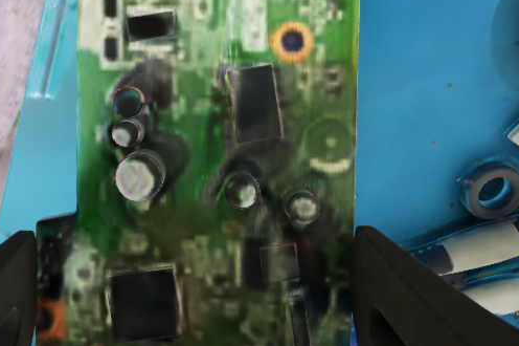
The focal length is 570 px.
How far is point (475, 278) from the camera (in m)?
0.23
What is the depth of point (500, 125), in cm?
20.6
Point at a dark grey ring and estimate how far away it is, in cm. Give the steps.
Location: (494, 211)
Edges: (469, 211), (513, 167)
Size in pixels = sqrt((513 - 469)**2 + (211 - 167)**2) = 62 px
True size ~ 2.2 cm
Distance = focal length * true size / size in pixels = 570 * 2.2 / 62 = 20.2 cm
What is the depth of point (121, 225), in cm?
11.3
